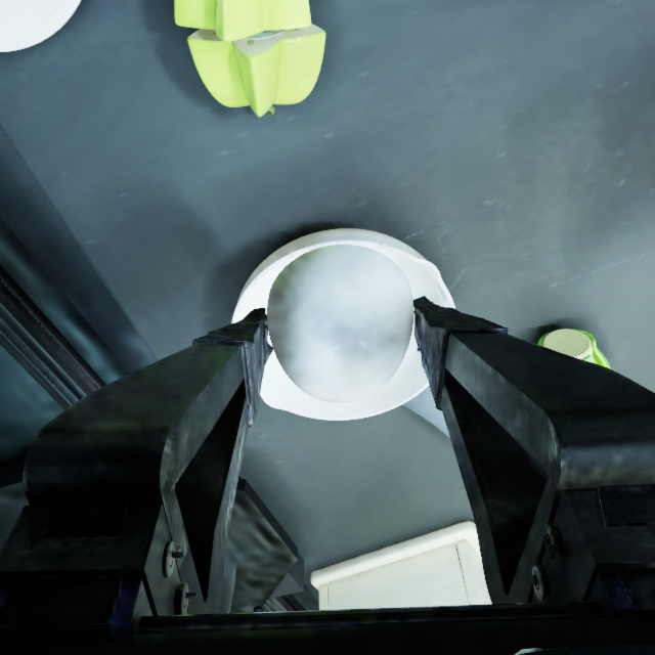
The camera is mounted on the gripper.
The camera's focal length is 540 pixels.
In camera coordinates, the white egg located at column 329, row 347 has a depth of 0.124 metres.
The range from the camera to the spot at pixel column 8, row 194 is 0.263 metres.
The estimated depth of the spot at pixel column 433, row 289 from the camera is 0.285 metres.
